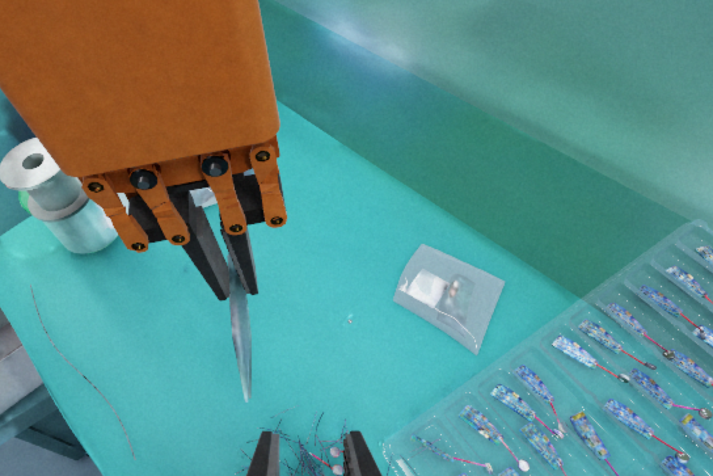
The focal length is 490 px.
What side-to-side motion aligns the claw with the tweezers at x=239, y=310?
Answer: The TCP must translate sideways to align with the tweezers at x=239, y=310, by 1.5 inches to the left.
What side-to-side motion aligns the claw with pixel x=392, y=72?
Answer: The TCP must translate sideways to align with pixel x=392, y=72, by 3.8 inches to the right.
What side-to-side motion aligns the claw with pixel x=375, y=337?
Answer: The TCP must translate sideways to align with pixel x=375, y=337, by 2.0 inches to the right.
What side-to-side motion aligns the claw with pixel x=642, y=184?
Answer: The TCP must translate sideways to align with pixel x=642, y=184, by 11.3 inches to the right.
